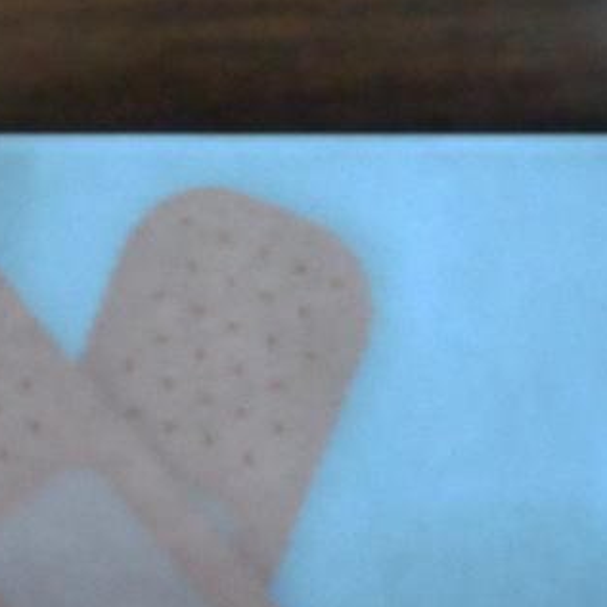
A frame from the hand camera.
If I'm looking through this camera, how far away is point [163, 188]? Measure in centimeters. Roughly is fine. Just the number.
6
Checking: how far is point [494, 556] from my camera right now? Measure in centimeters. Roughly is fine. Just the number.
7
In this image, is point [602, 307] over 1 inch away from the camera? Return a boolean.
true
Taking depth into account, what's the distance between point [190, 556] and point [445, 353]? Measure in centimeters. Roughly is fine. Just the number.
2
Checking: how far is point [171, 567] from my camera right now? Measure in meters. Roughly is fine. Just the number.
0.06
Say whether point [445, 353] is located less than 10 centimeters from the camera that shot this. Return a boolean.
true
